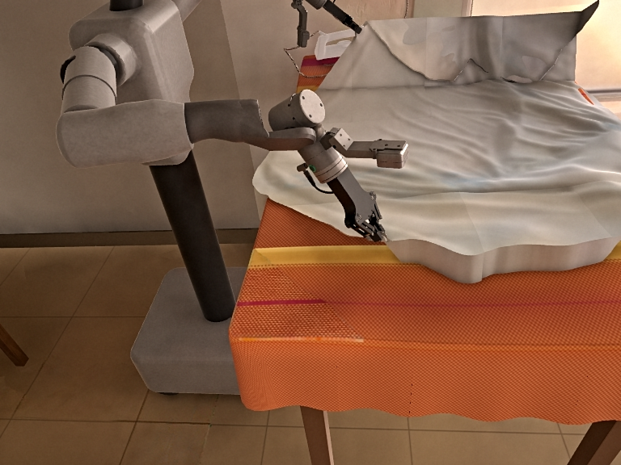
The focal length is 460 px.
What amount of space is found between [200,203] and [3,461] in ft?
3.958

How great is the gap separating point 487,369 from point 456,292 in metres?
0.129

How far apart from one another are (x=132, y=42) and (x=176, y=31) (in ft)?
0.588

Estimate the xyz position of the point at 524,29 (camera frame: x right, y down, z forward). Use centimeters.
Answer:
(62.1, -59.0, 132.8)

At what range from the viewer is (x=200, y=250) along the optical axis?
1.470 metres

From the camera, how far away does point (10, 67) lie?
1900 mm

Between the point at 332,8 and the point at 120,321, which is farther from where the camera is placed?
the point at 120,321

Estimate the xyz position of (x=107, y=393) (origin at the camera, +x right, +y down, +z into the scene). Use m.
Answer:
(-0.802, 0.636, 1.804)

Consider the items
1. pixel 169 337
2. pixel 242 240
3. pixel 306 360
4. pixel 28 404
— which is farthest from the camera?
pixel 242 240

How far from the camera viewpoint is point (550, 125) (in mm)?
1154

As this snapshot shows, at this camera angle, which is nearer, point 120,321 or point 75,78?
point 75,78

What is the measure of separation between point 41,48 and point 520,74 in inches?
70.40

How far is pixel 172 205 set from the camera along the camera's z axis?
1352mm

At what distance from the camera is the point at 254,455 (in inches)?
61.57

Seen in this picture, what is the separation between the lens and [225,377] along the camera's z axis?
1.608 metres

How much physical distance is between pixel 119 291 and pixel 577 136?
201.2 cm

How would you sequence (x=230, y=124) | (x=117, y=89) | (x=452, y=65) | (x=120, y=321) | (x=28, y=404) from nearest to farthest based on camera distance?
(x=230, y=124), (x=117, y=89), (x=452, y=65), (x=28, y=404), (x=120, y=321)

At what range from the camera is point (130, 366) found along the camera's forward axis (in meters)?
1.890

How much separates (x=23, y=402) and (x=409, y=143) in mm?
1773

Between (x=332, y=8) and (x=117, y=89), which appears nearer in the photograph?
(x=117, y=89)

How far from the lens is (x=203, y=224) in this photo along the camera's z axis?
142.8 cm

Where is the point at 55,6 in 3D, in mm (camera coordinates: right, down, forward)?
(-964, -857, 1728)

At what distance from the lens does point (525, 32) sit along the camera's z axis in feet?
4.358
